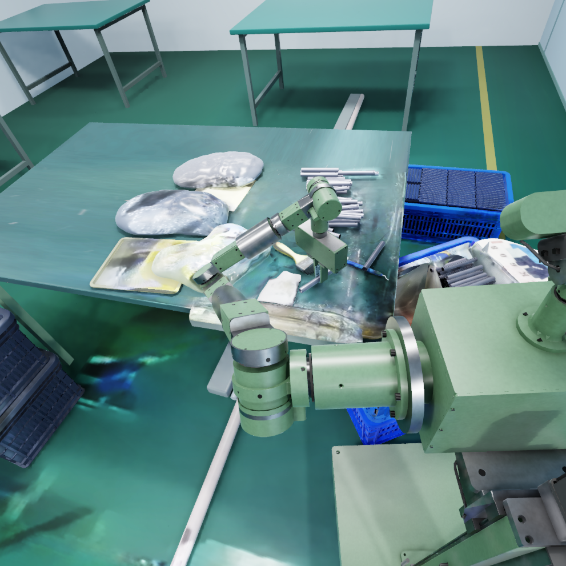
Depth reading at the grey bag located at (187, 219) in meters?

Roughly 1.24 m

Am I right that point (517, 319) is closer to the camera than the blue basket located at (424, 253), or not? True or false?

True

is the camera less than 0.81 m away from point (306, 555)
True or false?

False

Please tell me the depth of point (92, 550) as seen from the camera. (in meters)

Roughly 1.38 m

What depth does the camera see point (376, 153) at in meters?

Roughly 1.51 m

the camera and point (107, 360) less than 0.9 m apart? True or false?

False

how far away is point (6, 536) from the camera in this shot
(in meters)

Roughly 1.44 m

